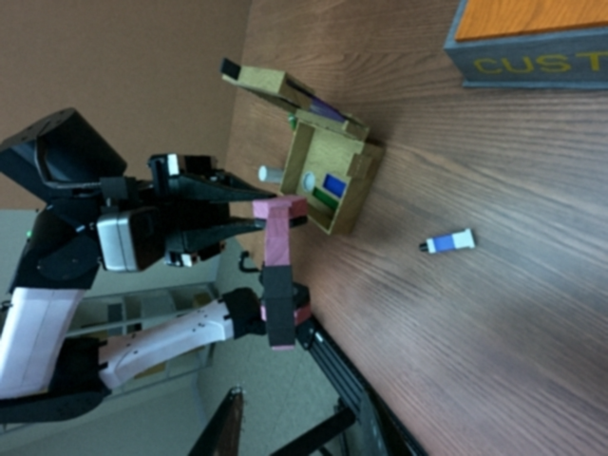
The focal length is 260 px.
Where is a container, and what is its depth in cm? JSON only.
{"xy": [522, 54], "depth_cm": 22.3}
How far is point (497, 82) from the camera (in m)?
0.28
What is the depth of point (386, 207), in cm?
40.5
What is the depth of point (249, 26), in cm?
78.0
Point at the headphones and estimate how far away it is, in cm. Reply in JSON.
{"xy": [276, 307], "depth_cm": 14.3}
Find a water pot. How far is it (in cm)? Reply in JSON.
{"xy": [275, 173], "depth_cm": 61.0}
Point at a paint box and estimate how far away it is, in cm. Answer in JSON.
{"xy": [332, 195], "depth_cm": 48.3}
